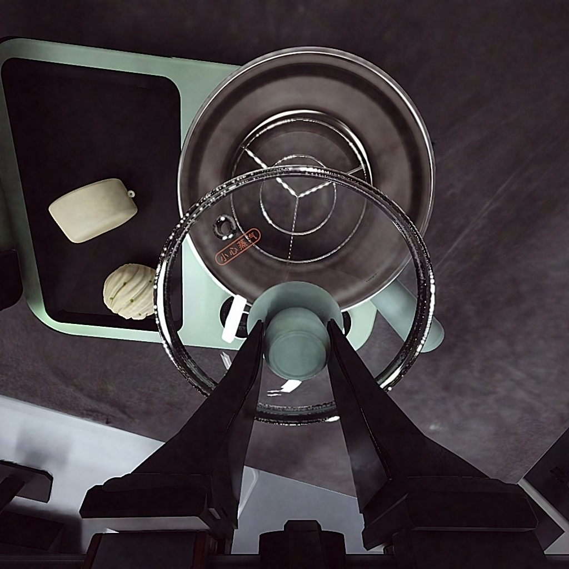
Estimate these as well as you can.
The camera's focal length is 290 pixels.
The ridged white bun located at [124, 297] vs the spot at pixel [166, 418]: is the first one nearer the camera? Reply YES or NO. YES.
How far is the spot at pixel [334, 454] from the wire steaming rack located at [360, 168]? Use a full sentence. The distance from the spot at pixel [334, 454] to the wire steaming rack located at [360, 168] is 412 mm.
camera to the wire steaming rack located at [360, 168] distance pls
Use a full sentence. The wire steaming rack located at [360, 168] has a depth from the camera of 222 mm.
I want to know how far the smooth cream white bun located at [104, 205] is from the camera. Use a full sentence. The camera is separated from the smooth cream white bun located at [104, 205] by 231 mm.
